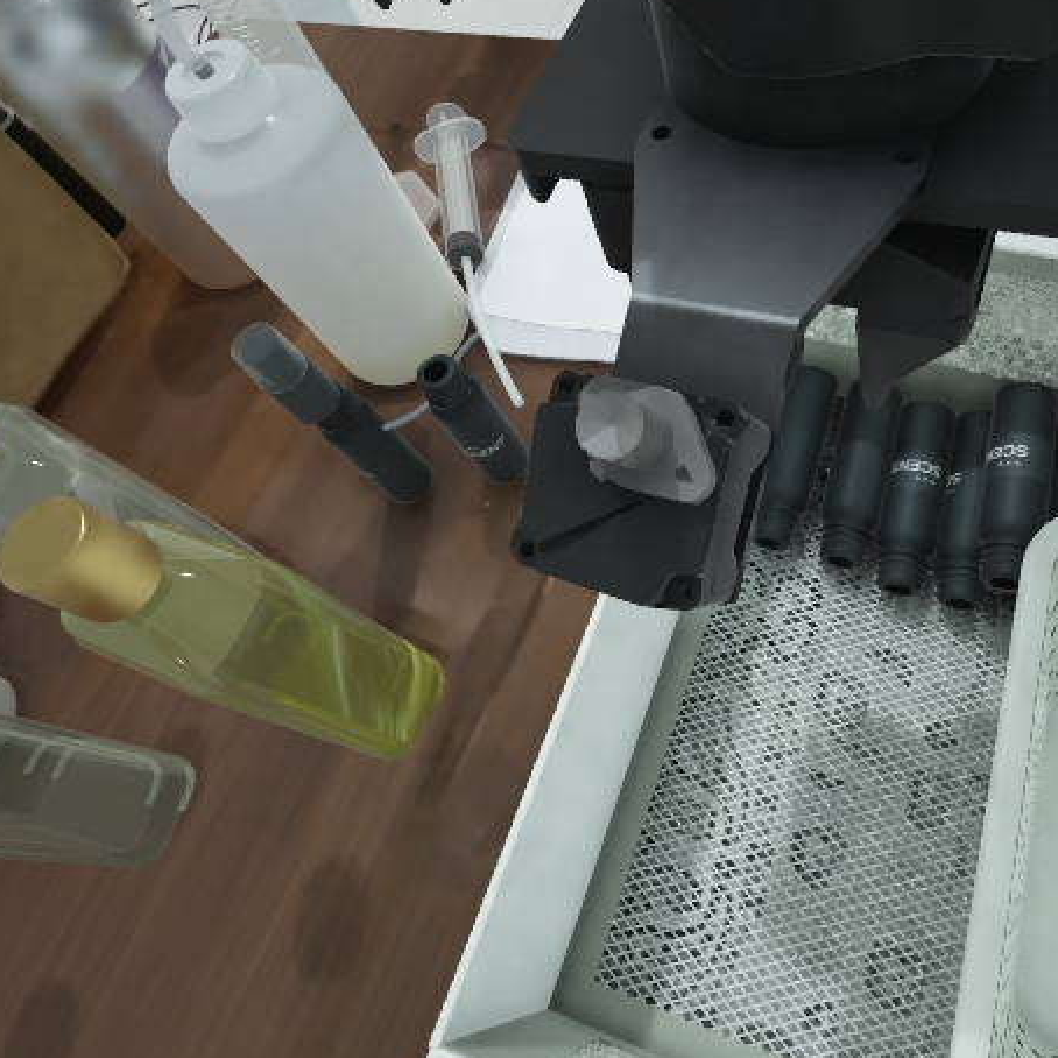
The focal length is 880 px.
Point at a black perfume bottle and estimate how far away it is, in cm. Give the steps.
Position in the image: (914, 504)
Endpoints: (897, 596), (930, 398)
Span in pixels = sqrt((930 - 897)^2 + (596 - 398)^2) = 201 px
Real span: about 8.2 cm
Depth = focal length * real span / span in pixels = 880 * 8.2 / 201 = 35.9 cm
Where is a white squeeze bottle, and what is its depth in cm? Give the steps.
Position in the image: (350, 217)
Endpoints: (258, 275), (398, 184)
Span in pixels = sqrt((398 - 258)^2 + (275 - 184)^2) = 167 px
Real span: about 7.1 cm
Depth = focal length * real span / span in pixels = 880 * 7.1 / 167 = 37.4 cm
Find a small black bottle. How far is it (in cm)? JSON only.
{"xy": [492, 439], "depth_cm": 37.6}
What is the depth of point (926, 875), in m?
0.302
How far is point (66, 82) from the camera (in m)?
0.386
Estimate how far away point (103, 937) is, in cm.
35.0
